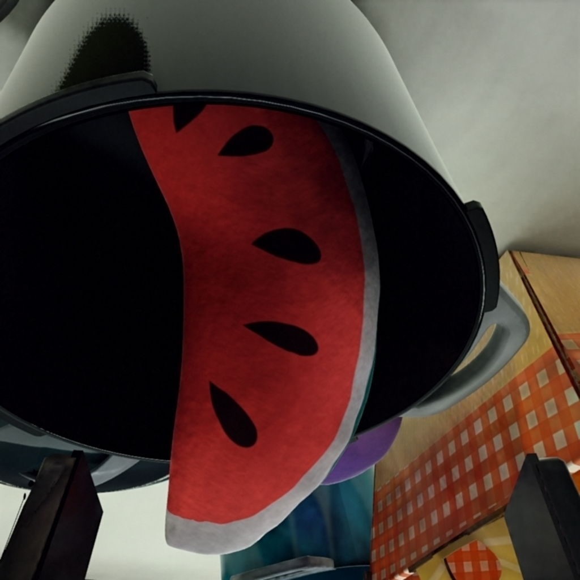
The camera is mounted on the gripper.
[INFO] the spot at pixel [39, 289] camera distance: 6.2 in
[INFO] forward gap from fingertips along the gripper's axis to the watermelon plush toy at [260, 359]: 0.3 in
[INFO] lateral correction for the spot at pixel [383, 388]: Right 0.9 in
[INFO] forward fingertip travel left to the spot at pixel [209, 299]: 0.7 in
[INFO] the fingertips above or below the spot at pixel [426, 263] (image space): Below
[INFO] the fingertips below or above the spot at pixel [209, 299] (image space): Below
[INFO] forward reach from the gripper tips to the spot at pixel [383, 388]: 1.0 in
